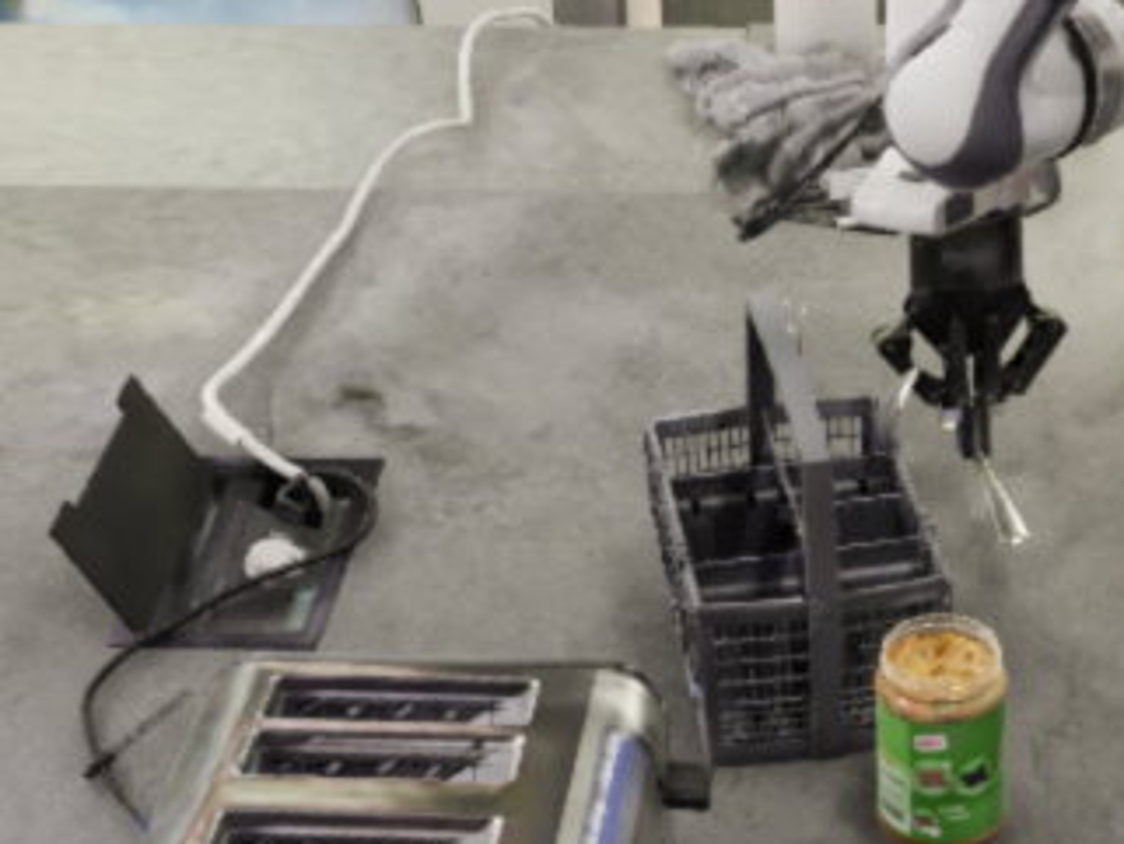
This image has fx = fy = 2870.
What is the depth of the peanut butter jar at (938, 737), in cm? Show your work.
Actual size ≈ 7.2 cm
Edge pixels: (876, 737), (1004, 737)
Apparent size = 1004 - 876 = 128 px
Distance = focal length * actual size / apparent size = 2870 * 7.2 / 128 = 161.4 cm
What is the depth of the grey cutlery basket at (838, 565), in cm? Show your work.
Actual size ≈ 27.6 cm
Edge pixels: (746, 335), (850, 753)
Apparent size = sqrt((850 - 746)^2 + (753 - 335)^2) = 431 px
Distance = focal length * actual size / apparent size = 2870 * 27.6 / 431 = 183.8 cm
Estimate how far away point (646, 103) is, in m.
2.561
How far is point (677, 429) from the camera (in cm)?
183.6
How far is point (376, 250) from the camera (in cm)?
230.6
